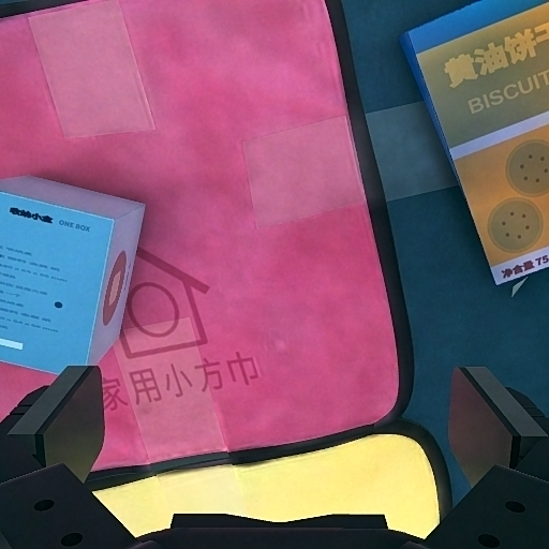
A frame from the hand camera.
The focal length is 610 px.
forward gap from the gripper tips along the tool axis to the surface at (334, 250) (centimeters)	21.7
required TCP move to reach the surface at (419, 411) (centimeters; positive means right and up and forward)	[+9.4, -11.2, +22.0]
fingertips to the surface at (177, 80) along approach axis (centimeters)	21.8
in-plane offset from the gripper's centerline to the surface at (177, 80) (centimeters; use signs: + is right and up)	[-5.6, +9.3]
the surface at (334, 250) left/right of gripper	right
